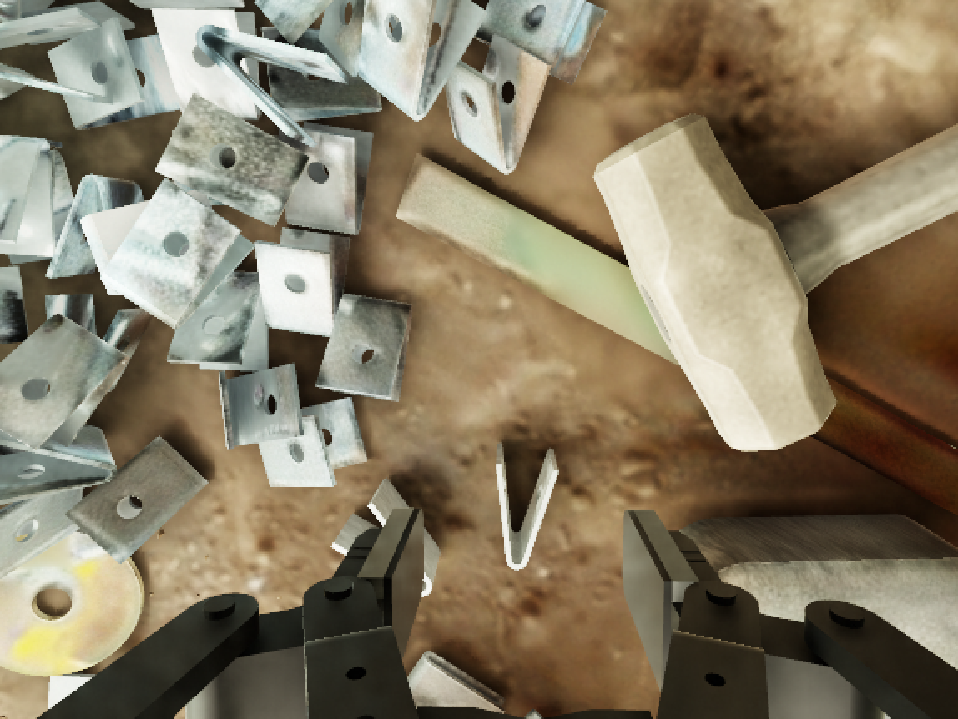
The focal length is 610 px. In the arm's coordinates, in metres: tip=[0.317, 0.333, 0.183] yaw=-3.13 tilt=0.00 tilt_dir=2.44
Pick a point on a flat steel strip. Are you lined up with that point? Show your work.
Flat steel strip: at (857, 434)
Where the gripper would land: (517, 429)
Offset right in the image ~ 0.141 m
Offset up in the image ~ 0.000 m
Image right, in the arm's axes = (cos(yaw), sin(yaw)) = (cos(-3.13), sin(-3.13)) = (-1.000, -0.012)
Image up, in the arm's axes = (-sin(yaw), cos(yaw)) = (0.012, -1.000)
Move = offset right * image right + offset up * image up = 0.141 * (-1.000, -0.012) + 0.000 * (0.012, -1.000) = (-0.141, -0.002) m
Goal = tip + move = (0.317, 0.333) + (-0.141, -0.002) = (0.176, 0.331) m
Length of the move = sqrt((-0.141)**2 + (-0.002)**2) = 0.141 m
Lined up (within 0.02 m)? 0.141 >= 0.02, so no
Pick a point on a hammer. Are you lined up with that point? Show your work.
Hammer: at (715, 309)
Where the gripper would land: (517, 429)
Offset right in the image ~ 0.066 m
Offset up in the image ~ 0.055 m
Image right, in the arm's axes = (cos(yaw), sin(yaw)) = (cos(-3.13), sin(-3.13)) = (-1.000, -0.012)
Image up, in the arm's axes = (-sin(yaw), cos(yaw)) = (0.012, -1.000)
Move = offset right * image right + offset up * image up = 0.066 * (-1.000, -0.012) + 0.055 * (0.012, -1.000) = (-0.065, -0.056) m
Goal = tip + move = (0.317, 0.333) + (-0.065, -0.056) = (0.252, 0.277) m
Length of the move = sqrt((-0.065)**2 + (-0.056)**2) = 0.086 m
Lined up (within 0.02 m)? 0.086 >= 0.02, so no
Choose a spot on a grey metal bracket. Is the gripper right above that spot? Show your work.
Grey metal bracket: at (536, 509)
Where the gripper would land: (517, 429)
Offset right in the image ~ 0.008 m
Offset up in the image ~ -0.027 m
Image right, in the arm's axes = (cos(yaw), sin(yaw)) = (cos(-3.13), sin(-3.13)) = (-1.000, -0.012)
Image up, in the arm's axes = (-sin(yaw), cos(yaw)) = (0.012, -1.000)
Move = offset right * image right + offset up * image up = 0.008 * (-1.000, -0.012) + (-0.027) * (0.012, -1.000) = (-0.008, 0.027) m
Goal = tip + move = (0.317, 0.333) + (-0.008, 0.027) = (0.309, 0.360) m
Length of the move = sqrt((-0.008)**2 + 0.027**2) = 0.028 m
Lined up (within 0.02 m)? 0.028 >= 0.02, so no
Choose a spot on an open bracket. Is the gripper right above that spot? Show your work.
Open bracket: at (196, 152)
Where the gripper would land: (517, 429)
Offset right in the image ~ -0.109 m
Offset up in the image ~ 0.107 m
Image right, in the arm's axes = (cos(yaw), sin(yaw)) = (cos(-3.13), sin(-3.13)) = (-1.000, -0.012)
Image up, in the arm's axes = (-sin(yaw), cos(yaw)) = (0.012, -1.000)
Move = offset right * image right + offset up * image up = -0.109 * (-1.000, -0.012) + 0.107 * (0.012, -1.000) = (0.110, -0.106) m
Goal = tip + move = (0.317, 0.333) + (0.110, -0.106) = (0.427, 0.227) m
Length of the move = sqrt(0.110**2 + (-0.106)**2) = 0.153 m
Lined up (within 0.02 m)? 0.153 >= 0.02, so no
